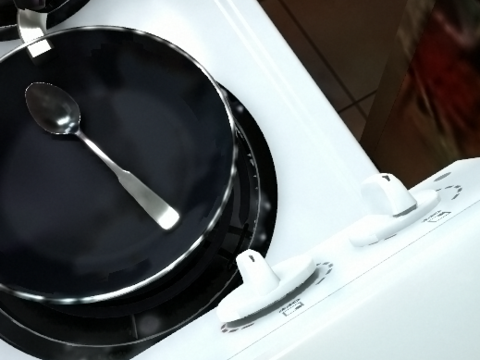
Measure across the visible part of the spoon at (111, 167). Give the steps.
Physical span ≈ 15.6 cm
Edges: (29, 85), (171, 227)
Span in pixels = √((171 - 29)² + (227 - 85)²) = 201 px
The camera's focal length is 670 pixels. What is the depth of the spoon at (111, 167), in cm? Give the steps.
Depth = focal length · physical span / span in pixels = 670 · 15.6 / 201 = 52.0 cm
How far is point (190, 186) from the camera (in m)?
0.49
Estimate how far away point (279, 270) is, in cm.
29.4
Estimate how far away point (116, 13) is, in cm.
55.8
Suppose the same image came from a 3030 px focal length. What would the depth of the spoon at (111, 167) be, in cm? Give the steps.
Depth = focal length · physical span / span in pixels = 3030 · 15.6 / 201 = 235.2 cm
